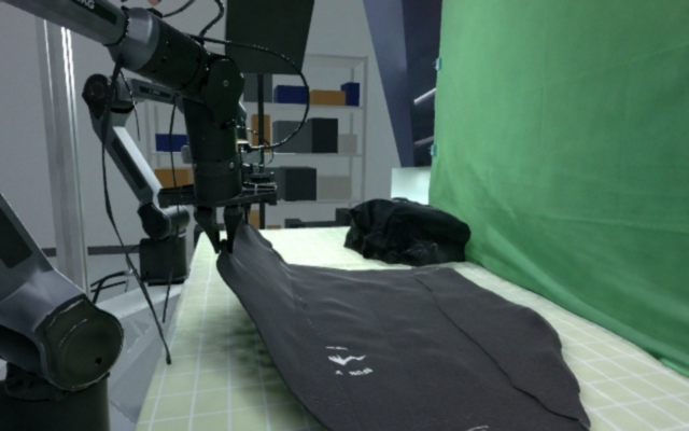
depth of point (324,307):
71.2 centimetres
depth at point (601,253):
73.2 centimetres
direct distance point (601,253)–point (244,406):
61.5 centimetres
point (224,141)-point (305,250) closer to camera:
point (224,141)
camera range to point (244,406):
48.2 centimetres
